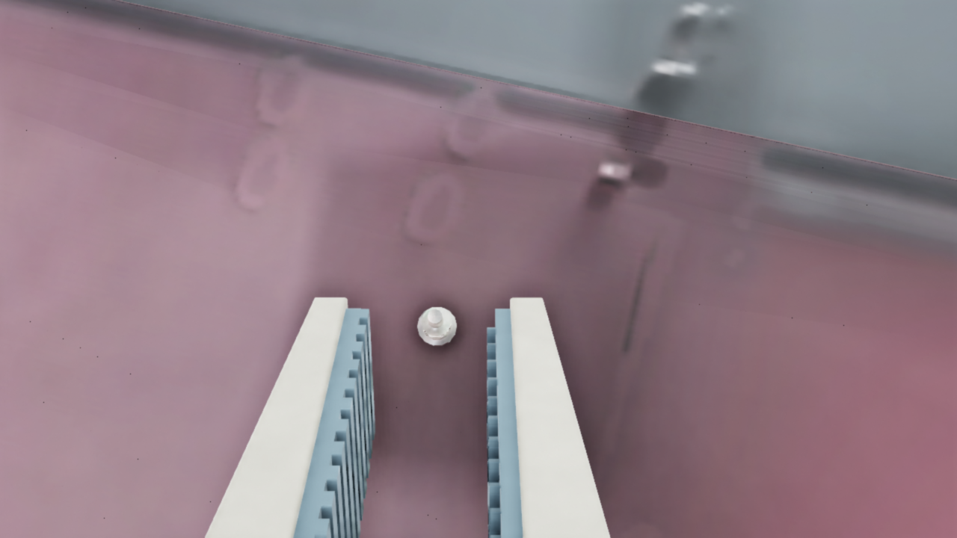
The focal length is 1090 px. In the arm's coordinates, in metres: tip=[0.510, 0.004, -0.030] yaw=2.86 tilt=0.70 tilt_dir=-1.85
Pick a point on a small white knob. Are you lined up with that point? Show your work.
Small white knob: pixel (434, 320)
Going straight down, the gripper lands at: (437, 401)
Offset right in the image ≈ 0.000 m
Offset up in the image ≈ 0.010 m
Image right, in the arm's axes = (cos(yaw), sin(yaw)) = (cos(2.86), sin(2.86)) = (-0.961, 0.278)
Image up, in the arm's axes = (-sin(yaw), cos(yaw)) = (-0.278, -0.961)
Move = offset right · image right + offset up · image up = 0.000 · (-0.961, 0.278) + 0.010 · (-0.278, -0.961) = (-0.003, -0.010) m
Goal = tip + move = (0.510, 0.004) + (-0.003, -0.010) = (0.507, -0.006) m
Length of the move = √((-0.003)² + (-0.010)²) = 0.010 m
Lined up (within 0.02 m)? 0.010 < 0.02, so yes
